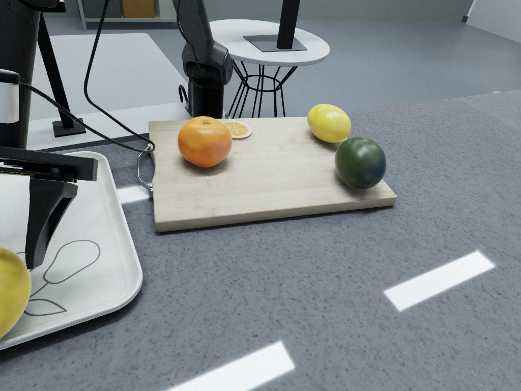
<question>0.029 m of clearance, enough for the orange at (203, 149)?</question>
<answer>no</answer>
<question>Width across the dark green fruit at (367, 158), please. (in m)</question>
<answer>0.074</answer>
<question>Could a parallel gripper set to 0.1 m close around the yellow fruit at (323, 125)?</question>
<answer>yes</answer>
